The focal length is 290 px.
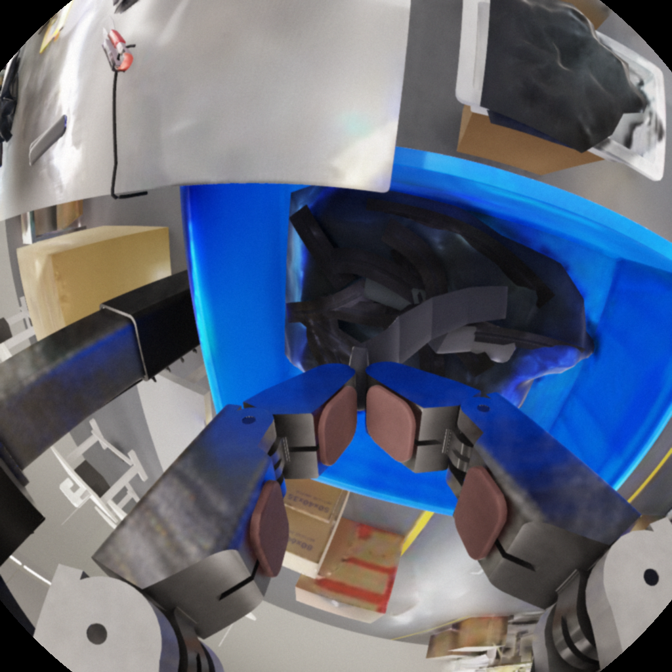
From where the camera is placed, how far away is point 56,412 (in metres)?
0.291

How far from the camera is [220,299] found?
0.327 metres

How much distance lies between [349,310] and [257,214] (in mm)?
179

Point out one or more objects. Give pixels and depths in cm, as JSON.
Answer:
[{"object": "dark fabric strip", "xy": [495, 353], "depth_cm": 31.7}]

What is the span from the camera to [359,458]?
395 mm

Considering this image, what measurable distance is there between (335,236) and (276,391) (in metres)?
0.276

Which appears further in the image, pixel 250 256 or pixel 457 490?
pixel 250 256

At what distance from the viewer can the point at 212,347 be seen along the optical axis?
32.4cm

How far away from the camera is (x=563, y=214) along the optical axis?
175mm

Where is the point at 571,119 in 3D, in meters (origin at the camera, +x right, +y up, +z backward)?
(0.320, 0.293, -0.228)

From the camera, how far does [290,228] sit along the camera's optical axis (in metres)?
0.413

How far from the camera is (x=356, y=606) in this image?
1.228 m

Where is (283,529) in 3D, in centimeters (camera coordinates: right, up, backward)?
(-1.6, -5.9, -7.5)

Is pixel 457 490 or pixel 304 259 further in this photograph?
pixel 304 259

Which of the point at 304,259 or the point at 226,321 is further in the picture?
the point at 304,259

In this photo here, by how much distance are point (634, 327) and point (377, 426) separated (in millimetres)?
401

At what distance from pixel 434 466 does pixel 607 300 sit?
429 mm

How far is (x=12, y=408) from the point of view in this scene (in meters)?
0.214
